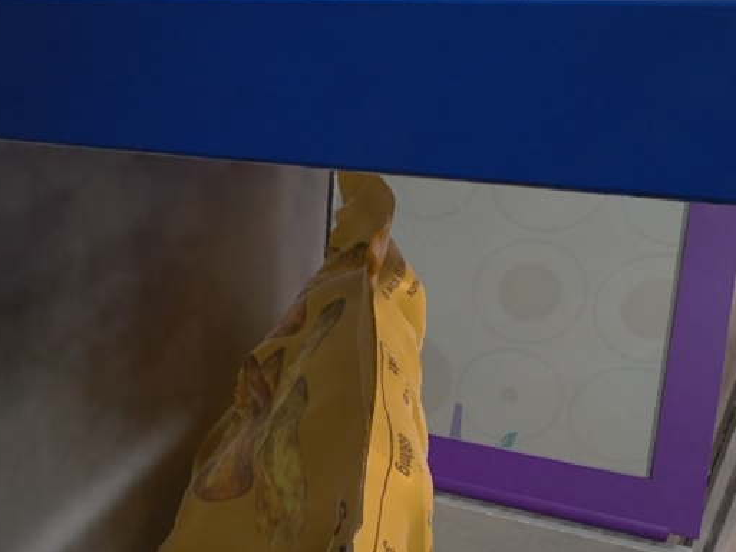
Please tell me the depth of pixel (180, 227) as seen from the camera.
0.102 m
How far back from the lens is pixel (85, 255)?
0.078 m
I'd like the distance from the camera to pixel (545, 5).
0.020 m
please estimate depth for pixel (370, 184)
0.139 m
